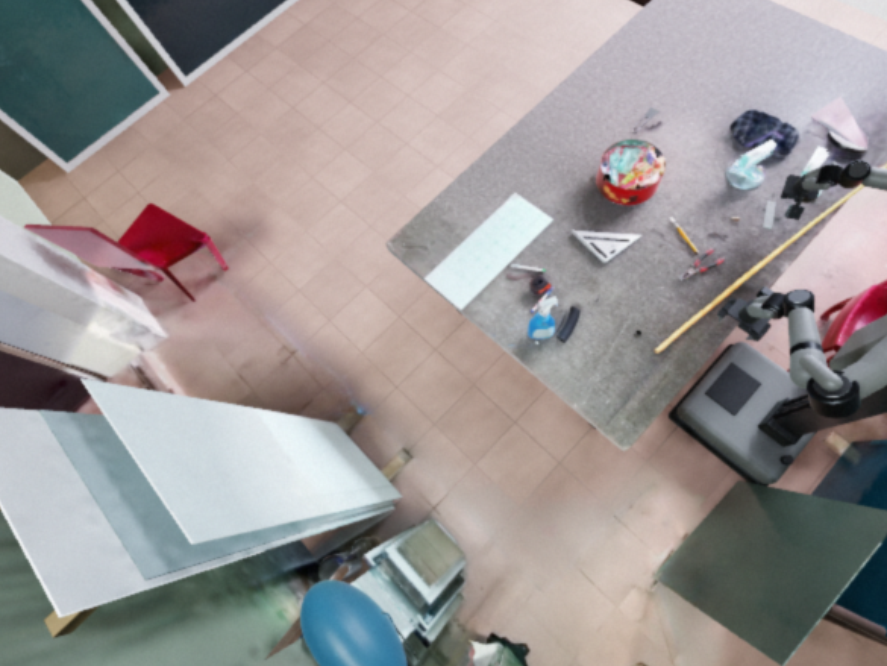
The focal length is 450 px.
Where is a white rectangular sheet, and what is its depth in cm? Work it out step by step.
Location: (454, 273)
Endpoints: (442, 294), (534, 206)
Size in pixels = √((534 - 442)² + (294 - 206)²) = 127 px
Actual size ≈ 51.3 cm
Distance = focal length × actual size / size in pixels = 450 × 51.3 / 127 = 181.8 cm
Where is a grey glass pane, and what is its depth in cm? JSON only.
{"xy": [784, 587], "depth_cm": 145.6}
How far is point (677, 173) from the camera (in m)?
1.766
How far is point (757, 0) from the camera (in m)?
2.004
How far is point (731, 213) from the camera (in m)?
1.685
